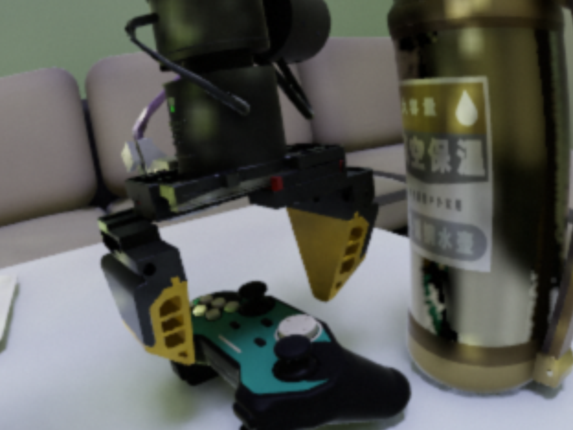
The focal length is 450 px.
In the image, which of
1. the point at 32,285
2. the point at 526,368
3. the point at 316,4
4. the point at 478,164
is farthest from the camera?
the point at 32,285

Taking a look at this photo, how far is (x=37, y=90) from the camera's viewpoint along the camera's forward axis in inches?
44.20

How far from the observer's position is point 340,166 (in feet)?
0.765

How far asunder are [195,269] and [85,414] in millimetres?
247

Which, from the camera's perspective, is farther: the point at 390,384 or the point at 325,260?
the point at 325,260

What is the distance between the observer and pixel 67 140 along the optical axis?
3.827 ft

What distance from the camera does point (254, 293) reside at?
0.262m

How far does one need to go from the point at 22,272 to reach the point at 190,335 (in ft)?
1.409

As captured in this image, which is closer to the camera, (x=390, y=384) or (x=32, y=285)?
(x=390, y=384)

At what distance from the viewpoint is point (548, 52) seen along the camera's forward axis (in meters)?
0.181

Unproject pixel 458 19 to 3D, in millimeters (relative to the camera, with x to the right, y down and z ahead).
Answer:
(80, -88, 183)

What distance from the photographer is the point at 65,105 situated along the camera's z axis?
45.92 inches

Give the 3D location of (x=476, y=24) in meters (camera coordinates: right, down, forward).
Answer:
(0.087, -0.085, 0.180)

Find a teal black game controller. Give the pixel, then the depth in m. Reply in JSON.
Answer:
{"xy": [298, 350], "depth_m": 0.200}

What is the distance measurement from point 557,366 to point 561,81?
0.486 ft

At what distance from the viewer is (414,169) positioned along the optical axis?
235 mm

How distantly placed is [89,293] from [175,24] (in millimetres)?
340

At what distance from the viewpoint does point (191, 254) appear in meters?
0.529
